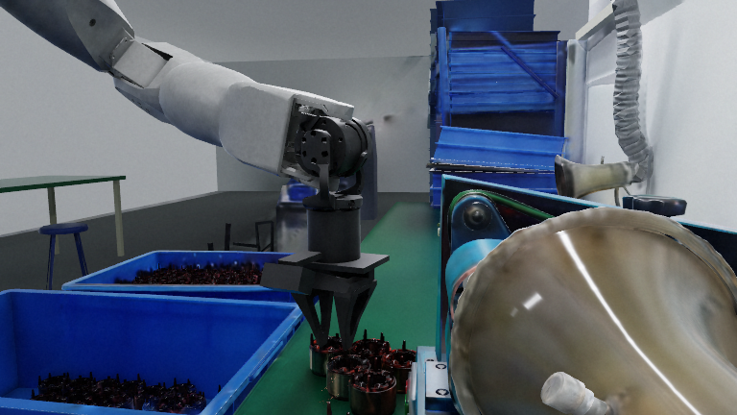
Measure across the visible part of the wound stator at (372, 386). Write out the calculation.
Actual span ≈ 4.7 cm
Edges: (349, 386), (396, 386)
Span in the image = 396 - 349 = 47 px
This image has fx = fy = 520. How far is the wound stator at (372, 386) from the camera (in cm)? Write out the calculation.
Depth = focal length * actual span / span in the image = 520 * 4.7 / 47 = 52.0 cm
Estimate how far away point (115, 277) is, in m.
1.130
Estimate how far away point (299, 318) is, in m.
0.799
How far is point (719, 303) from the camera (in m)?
0.302
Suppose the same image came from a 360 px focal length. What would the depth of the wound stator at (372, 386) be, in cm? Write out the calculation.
Depth = focal length * actual span / span in the image = 360 * 4.7 / 47 = 36.0 cm
